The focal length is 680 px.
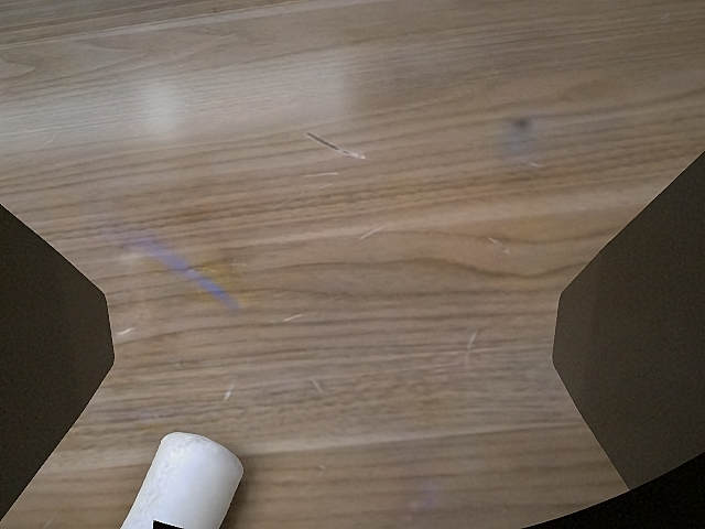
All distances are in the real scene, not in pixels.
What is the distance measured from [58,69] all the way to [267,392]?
263mm

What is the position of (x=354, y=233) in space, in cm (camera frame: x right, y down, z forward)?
(0.1, -1.6, 34.4)

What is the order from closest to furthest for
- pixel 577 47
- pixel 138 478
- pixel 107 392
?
pixel 138 478 < pixel 107 392 < pixel 577 47

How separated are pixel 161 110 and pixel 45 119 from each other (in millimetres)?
71

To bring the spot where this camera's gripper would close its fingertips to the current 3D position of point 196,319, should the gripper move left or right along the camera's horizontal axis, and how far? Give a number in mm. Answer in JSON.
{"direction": "left", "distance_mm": 72}

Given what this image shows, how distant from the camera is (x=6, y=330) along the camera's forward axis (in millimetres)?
73

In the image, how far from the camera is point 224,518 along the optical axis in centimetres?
27.8

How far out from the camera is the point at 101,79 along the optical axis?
420mm

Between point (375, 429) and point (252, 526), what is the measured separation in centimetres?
6.3

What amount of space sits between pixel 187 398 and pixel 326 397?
63 millimetres

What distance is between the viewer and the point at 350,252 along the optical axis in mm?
338

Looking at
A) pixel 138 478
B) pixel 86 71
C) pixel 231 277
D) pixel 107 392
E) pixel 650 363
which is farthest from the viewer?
pixel 86 71

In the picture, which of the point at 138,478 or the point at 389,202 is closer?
the point at 138,478

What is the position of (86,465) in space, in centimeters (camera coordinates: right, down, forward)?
(-11.6, 8.7, 29.5)

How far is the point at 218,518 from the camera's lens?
262 mm

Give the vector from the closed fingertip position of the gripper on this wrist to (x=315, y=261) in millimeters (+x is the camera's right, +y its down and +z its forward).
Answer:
(-15, -11, 234)

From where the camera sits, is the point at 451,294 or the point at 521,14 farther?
the point at 521,14

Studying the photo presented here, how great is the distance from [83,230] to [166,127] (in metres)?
0.078

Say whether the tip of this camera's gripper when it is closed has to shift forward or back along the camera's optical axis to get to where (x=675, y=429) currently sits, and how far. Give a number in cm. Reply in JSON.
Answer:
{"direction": "back", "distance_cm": 3.6}

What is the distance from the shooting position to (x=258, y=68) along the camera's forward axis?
0.411m

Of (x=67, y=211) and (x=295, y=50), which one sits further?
(x=295, y=50)

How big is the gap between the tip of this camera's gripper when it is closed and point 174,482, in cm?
18.1

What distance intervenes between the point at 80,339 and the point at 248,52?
0.358 meters

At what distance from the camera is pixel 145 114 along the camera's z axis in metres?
0.401

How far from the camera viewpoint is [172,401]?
0.307 metres

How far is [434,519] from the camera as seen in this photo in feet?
0.886

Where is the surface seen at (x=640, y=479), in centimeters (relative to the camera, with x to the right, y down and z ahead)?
(3.2, 2.4, 7.5)
